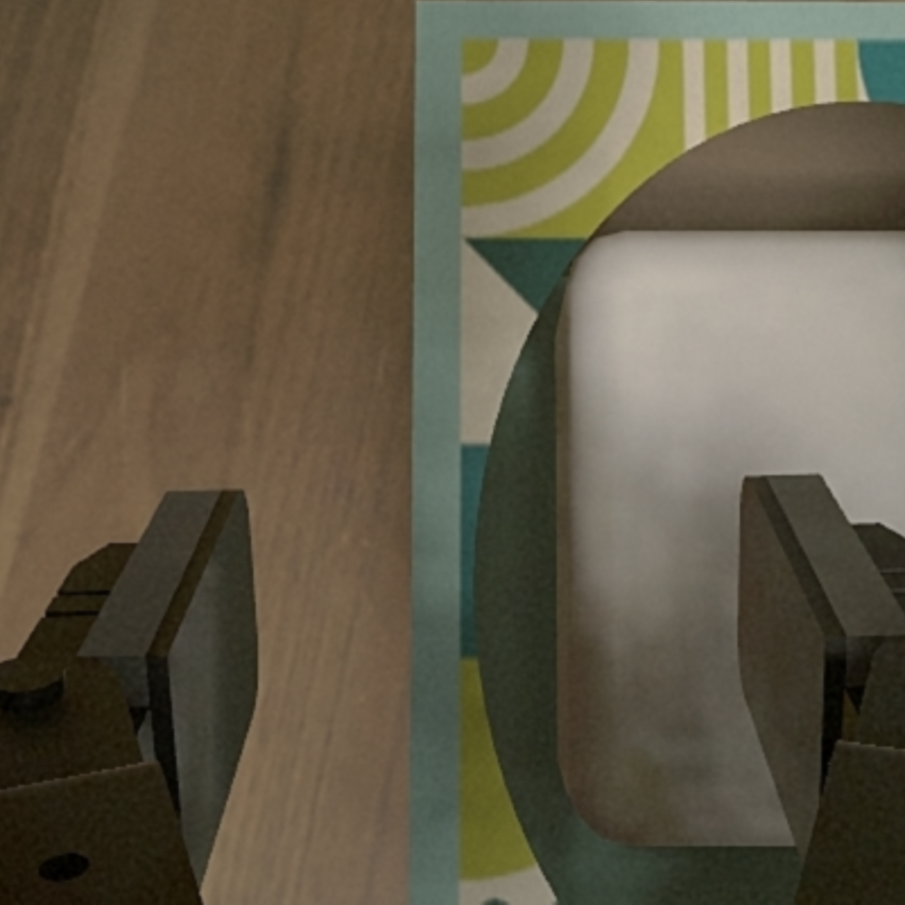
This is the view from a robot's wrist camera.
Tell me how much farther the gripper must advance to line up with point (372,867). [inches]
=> Approx. 6.9 in.
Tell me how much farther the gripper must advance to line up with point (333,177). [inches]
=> Approx. 9.5 in.
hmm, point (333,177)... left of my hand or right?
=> Point (333,177)? left.
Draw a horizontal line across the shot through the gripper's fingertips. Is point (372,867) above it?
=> No.
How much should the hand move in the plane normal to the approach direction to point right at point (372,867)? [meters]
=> Move the gripper 0.026 m to the left and 0.142 m down.
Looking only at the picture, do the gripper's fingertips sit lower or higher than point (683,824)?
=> The gripper's fingertips are higher in the picture.
